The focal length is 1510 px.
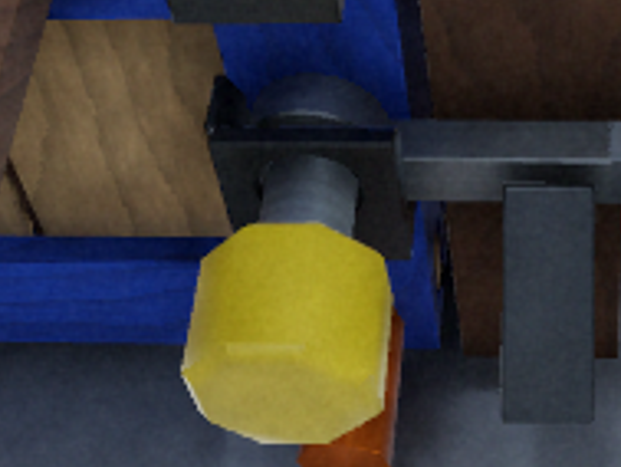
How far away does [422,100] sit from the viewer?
0.545ft

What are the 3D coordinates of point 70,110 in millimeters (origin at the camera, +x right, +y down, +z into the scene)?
(-26, -13, 166)

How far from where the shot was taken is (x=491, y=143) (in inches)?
5.87

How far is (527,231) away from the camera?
0.479ft

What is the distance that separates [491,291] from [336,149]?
4.2cm

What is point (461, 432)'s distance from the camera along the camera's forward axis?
184mm

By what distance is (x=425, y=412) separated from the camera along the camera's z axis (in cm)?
18.6

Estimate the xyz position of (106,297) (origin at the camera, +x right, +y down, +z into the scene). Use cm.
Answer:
(-2.4, 0.8, 18.8)

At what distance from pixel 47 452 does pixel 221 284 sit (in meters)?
0.064

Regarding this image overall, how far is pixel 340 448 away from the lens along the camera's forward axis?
0.555ft

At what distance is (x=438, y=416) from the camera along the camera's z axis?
186mm

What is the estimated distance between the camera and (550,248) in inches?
5.73

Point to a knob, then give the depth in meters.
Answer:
[267,366], 0.130 meters
